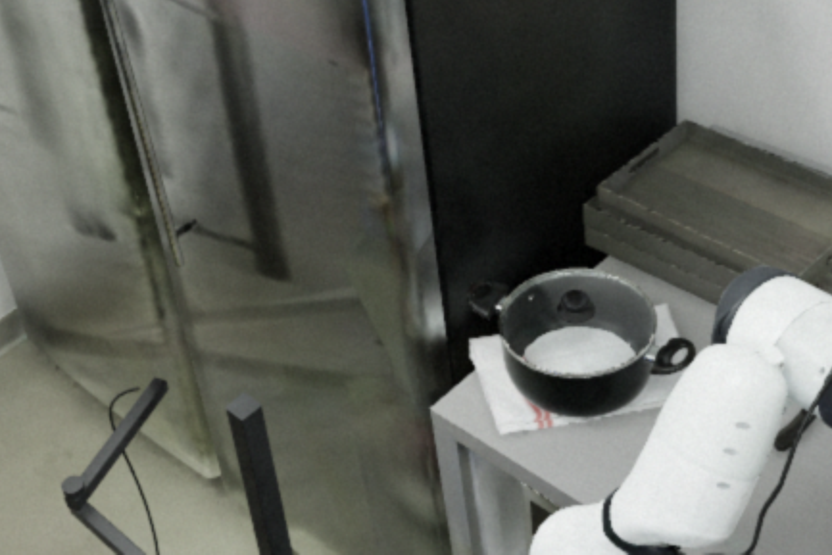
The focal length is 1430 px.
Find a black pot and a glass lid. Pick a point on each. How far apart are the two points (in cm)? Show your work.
Black pot: at (575, 402), depth ≈ 220.9 cm
Glass lid: at (608, 340), depth ≈ 220.6 cm
Difference in the image plane ≈ 10.8 cm
Depth difference = 220.9 − 220.6 = 0.3 cm
Straight-line distance = √(difference in the image plane² + depth difference²) = √(10.8² + 0.3²) = 10.8 cm
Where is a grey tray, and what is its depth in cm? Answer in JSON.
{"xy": [677, 260], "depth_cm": 243.5}
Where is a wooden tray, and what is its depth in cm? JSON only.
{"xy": [734, 179], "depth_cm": 255.8}
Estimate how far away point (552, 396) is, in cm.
222.0
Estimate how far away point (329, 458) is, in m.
2.805
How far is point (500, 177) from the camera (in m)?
2.381
